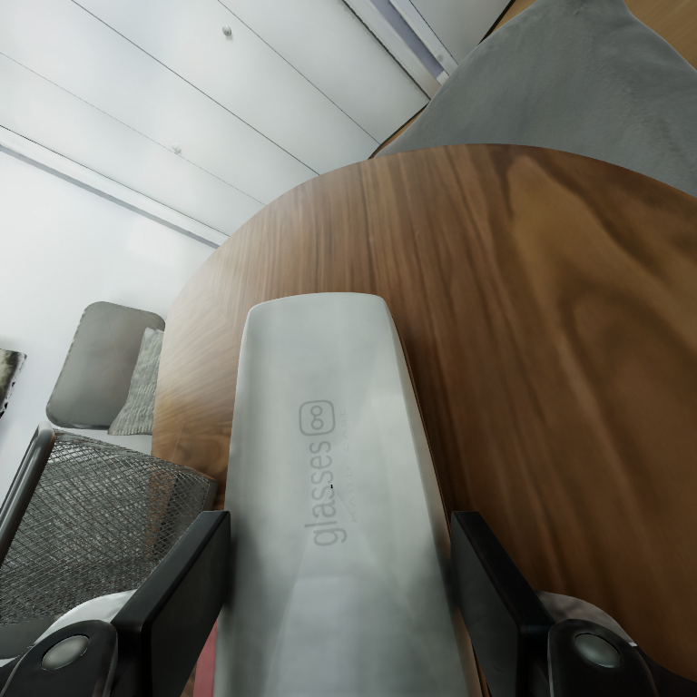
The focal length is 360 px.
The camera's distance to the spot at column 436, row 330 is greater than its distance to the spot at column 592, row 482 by 2.3 inches.
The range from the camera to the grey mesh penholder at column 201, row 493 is 10.5 inches.
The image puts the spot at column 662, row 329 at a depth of 3.8 inches.
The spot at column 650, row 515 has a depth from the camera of 3.4 inches.
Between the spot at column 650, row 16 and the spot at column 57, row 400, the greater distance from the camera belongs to the spot at column 57, row 400.
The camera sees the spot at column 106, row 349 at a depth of 66.2 inches.
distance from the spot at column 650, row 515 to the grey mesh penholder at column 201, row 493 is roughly 10.5 inches
